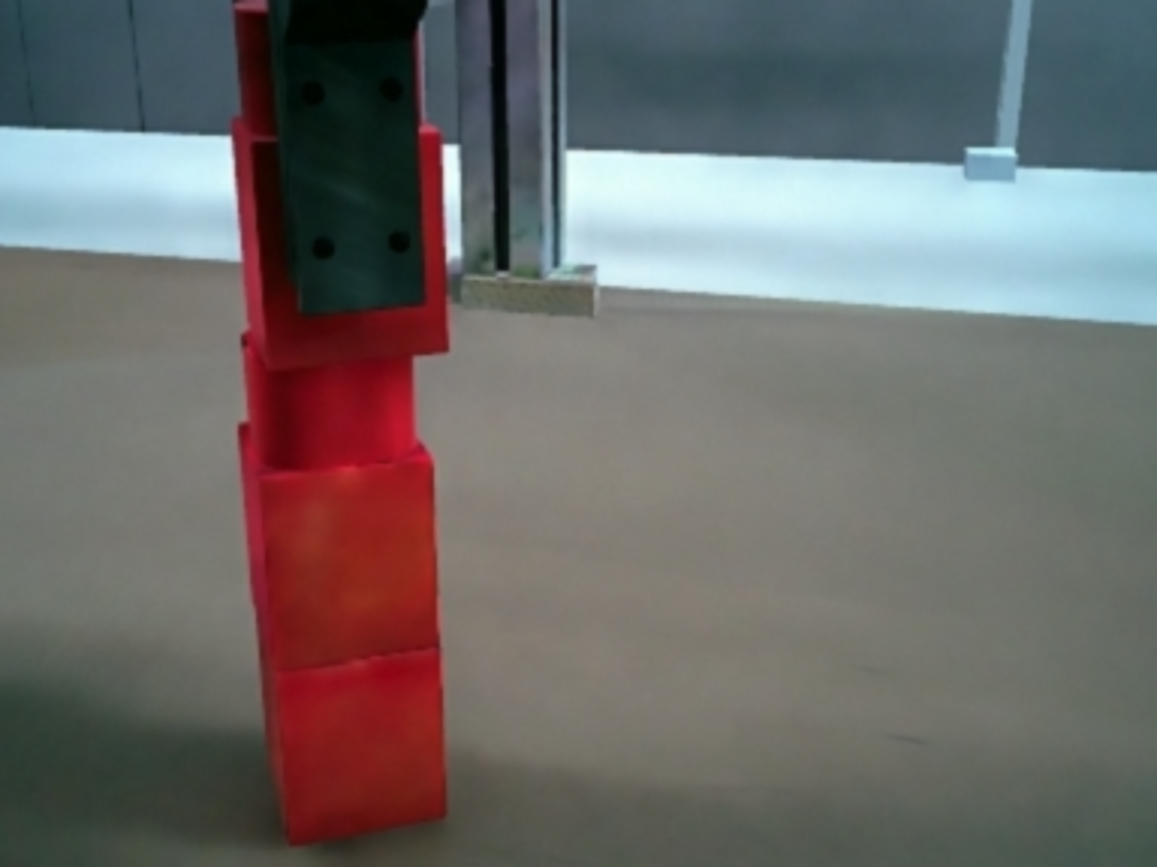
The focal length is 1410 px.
Q: how wide the red block at x=317, y=570 is?
a: 64mm
b: 111mm
c: 37mm
d: 192mm
A: c
Q: What depth would a depth sensor at the camera report for the red block at x=317, y=570?
a: 256mm
b: 463mm
A: a
